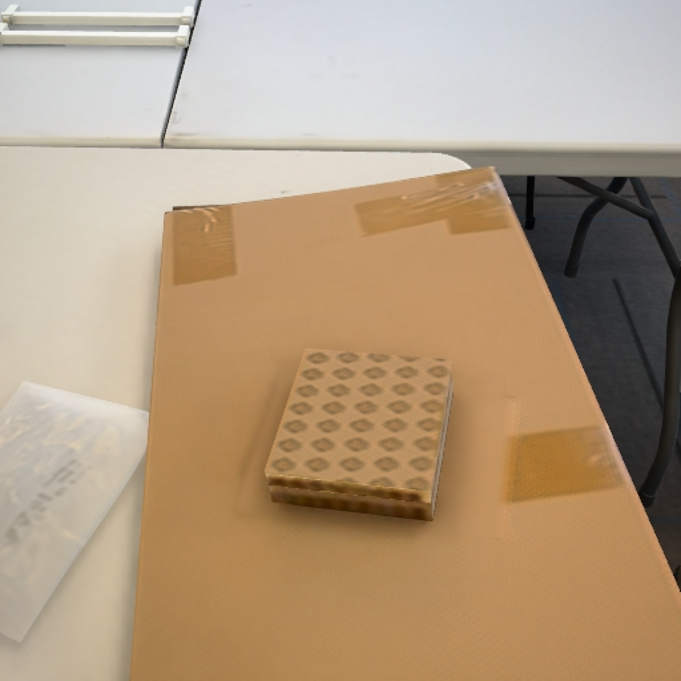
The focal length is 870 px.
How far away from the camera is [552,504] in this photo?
1.699ft

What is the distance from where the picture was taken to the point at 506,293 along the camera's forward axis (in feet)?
2.16

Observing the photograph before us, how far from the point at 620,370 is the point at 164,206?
1.18 meters

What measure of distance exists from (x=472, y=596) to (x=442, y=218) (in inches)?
13.90

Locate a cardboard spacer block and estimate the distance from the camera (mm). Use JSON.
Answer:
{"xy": [310, 500], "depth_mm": 529}

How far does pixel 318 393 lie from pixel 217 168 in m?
0.43

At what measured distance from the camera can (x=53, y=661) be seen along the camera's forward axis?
0.51m

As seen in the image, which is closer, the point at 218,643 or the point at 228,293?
the point at 218,643

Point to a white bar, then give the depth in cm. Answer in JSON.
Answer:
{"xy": [182, 32], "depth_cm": 110.8}

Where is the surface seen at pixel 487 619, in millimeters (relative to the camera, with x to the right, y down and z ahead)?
(79, 151, 470)

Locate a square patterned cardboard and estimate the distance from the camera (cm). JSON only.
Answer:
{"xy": [401, 412], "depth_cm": 53.6}

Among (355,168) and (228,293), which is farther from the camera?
(355,168)

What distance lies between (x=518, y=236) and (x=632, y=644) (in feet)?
1.16

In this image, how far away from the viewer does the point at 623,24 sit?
1.18 meters

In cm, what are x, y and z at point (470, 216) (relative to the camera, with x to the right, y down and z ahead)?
(10.9, -10.5, 73.3)

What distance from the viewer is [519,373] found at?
59.7 cm

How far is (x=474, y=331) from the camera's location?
63.0 cm

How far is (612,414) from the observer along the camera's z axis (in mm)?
1663

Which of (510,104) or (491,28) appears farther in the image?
(491,28)

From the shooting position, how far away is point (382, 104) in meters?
1.01
